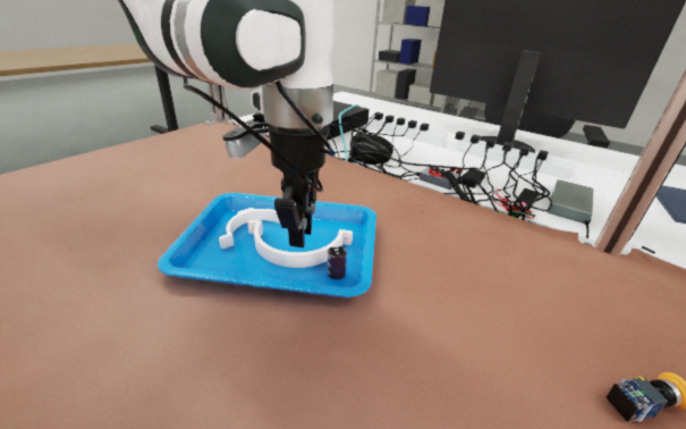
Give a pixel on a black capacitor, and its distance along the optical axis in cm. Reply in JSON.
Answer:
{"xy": [333, 266], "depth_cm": 56.0}

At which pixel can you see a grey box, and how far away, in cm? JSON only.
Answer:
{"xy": [564, 203], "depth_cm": 80.2}

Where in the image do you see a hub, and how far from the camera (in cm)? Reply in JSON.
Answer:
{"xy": [438, 177], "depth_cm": 90.6}

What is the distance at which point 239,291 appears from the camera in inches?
21.64

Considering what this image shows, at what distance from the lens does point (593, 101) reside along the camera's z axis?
1.010 meters

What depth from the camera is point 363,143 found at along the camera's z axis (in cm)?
104.7

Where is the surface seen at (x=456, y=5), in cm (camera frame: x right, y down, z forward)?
(35.9, -65.9, 111.3)

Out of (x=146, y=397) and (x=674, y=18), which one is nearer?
(x=146, y=397)

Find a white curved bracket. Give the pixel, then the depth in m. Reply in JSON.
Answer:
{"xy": [281, 259], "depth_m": 0.591}

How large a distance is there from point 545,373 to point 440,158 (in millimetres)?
743

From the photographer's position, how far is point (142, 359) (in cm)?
44.1

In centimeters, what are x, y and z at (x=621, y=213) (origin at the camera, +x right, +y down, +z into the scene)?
(50.2, -0.1, 62.9)

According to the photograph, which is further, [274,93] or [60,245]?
[60,245]

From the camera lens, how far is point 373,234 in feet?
2.114

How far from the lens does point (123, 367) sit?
16.95 inches

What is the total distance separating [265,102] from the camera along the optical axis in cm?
42.6

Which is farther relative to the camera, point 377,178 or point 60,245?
point 377,178

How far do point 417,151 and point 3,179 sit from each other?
3.503 ft

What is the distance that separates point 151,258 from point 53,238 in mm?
196

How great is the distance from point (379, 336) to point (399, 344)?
1.16 inches

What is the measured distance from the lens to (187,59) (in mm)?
340
